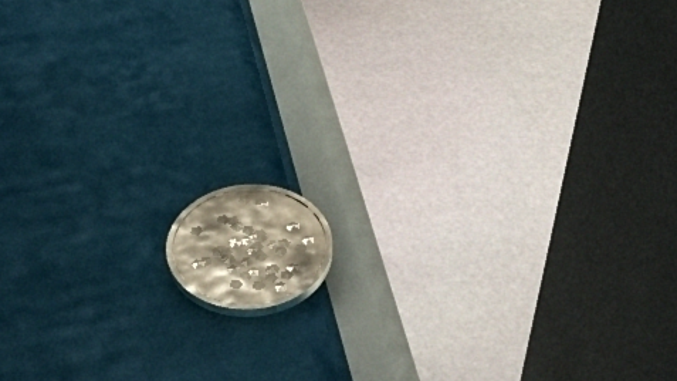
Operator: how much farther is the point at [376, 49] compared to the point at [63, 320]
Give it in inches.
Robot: The extra depth of the point at [376, 49] over the point at [63, 320] is 47.1 inches.
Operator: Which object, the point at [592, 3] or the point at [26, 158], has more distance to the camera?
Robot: Measured from the camera, the farther of the point at [592, 3] and the point at [26, 158] is the point at [592, 3].
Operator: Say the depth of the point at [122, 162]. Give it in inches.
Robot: In camera coordinates, the point at [122, 162] has a depth of 8.1 inches.
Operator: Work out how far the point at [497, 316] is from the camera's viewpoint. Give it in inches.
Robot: From the look of it, the point at [497, 316] is 44.1 inches from the camera.
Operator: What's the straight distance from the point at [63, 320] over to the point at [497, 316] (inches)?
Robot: A string stretched from the point at [63, 320] to the point at [497, 316] would measure 37.8 inches.
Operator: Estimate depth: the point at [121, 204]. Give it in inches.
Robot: The camera is separated from the point at [121, 204] by 7.9 inches.
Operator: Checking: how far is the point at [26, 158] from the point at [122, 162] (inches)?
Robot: The vector from the point at [26, 158] to the point at [122, 162] has a length of 0.6 inches.
